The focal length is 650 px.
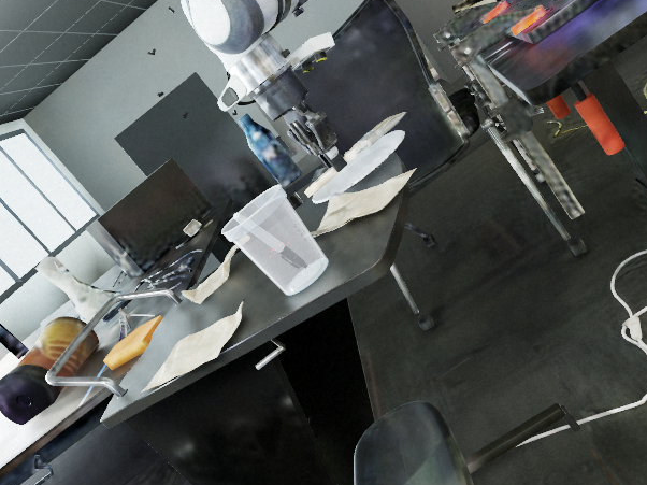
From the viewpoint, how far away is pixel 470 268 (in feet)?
7.364

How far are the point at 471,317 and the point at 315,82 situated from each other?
2.763ft

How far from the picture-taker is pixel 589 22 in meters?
0.621

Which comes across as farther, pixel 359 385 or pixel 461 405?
pixel 461 405

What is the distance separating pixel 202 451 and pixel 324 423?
35.8 centimetres

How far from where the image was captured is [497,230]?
7.706ft

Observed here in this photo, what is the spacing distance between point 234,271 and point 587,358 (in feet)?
2.872

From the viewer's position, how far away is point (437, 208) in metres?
2.933

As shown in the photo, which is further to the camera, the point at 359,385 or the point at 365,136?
the point at 359,385

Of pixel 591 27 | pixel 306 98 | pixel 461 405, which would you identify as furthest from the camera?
pixel 306 98

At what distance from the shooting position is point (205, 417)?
0.934 m

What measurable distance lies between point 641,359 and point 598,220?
25.97 inches

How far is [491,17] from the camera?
910 millimetres

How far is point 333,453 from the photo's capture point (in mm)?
1298

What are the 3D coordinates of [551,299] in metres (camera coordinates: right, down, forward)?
(0.615, 0.154, 1.781)

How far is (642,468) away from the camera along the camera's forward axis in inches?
46.46

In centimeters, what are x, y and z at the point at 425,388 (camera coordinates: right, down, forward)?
(28.2, 40.7, 182.3)
